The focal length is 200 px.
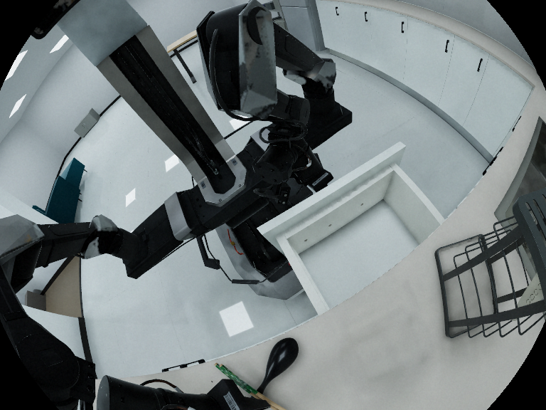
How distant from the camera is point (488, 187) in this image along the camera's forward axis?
25.2 centimetres

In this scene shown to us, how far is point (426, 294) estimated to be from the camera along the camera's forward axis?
0.23 meters

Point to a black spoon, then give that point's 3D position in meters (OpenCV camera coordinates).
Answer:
(281, 351), at (0.012, 0.212, 0.242)

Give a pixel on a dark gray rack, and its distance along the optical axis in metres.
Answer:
(482, 257), 0.134 metres

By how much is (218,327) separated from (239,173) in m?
1.00

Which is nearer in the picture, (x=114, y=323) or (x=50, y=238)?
(x=50, y=238)

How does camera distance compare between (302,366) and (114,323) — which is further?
(114,323)

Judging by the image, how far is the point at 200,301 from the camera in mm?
1147

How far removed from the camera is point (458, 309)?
199 mm

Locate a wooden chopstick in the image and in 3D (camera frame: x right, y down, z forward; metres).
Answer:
(228, 374), at (-0.068, 0.260, 0.233)

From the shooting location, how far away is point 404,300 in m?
0.24

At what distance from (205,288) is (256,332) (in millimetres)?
432

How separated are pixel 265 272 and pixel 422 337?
81.2 cm

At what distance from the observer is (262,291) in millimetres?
834

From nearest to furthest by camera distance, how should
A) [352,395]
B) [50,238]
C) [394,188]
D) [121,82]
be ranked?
[50,238]
[352,395]
[121,82]
[394,188]

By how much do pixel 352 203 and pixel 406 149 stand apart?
1169 millimetres

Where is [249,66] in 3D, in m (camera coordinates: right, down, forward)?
(-0.025, -0.147, 0.181)

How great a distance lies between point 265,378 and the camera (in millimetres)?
223

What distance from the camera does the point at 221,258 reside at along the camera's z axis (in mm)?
1244

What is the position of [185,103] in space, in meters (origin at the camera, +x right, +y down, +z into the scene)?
(-0.203, -0.236, 0.406)
